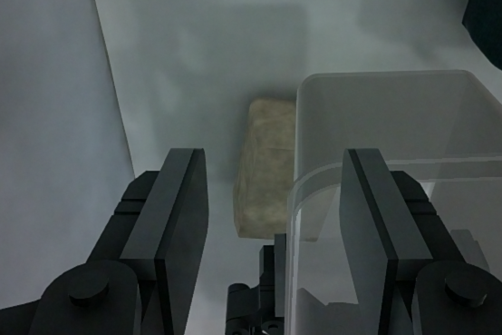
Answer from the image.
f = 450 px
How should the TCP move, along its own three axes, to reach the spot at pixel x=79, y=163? Go 10.4 cm left, 6.7 cm down and 13.1 cm forward.
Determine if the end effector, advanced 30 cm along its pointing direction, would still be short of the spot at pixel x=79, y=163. no
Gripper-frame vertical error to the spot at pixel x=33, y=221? Nudge it 6.1 cm down.
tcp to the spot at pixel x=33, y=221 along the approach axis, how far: About 7.3 cm, forward only.
